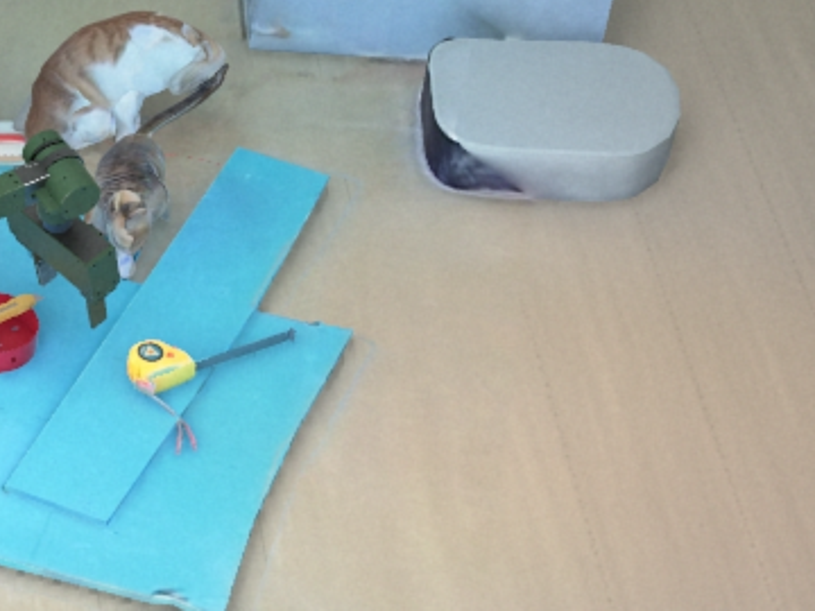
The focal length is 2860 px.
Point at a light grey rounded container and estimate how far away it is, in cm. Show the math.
Location: (630, 118)
Edge pixels: (421, 115), (676, 124)
Span in the image = √((676 - 421)² + (124 - 115)²) = 255 px
True span ≈ 35.6 cm
Depth = focal length · true span / span in the image = 2860 · 35.6 / 255 = 399.3 cm
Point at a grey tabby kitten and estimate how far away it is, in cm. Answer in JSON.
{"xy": [127, 207], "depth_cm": 361.5}
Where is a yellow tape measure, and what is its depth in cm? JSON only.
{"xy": [150, 372], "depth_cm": 347.0}
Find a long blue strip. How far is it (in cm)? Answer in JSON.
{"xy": [98, 422], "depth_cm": 343.9}
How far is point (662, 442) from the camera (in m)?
3.581
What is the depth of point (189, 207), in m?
3.837
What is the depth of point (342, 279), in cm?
375.7
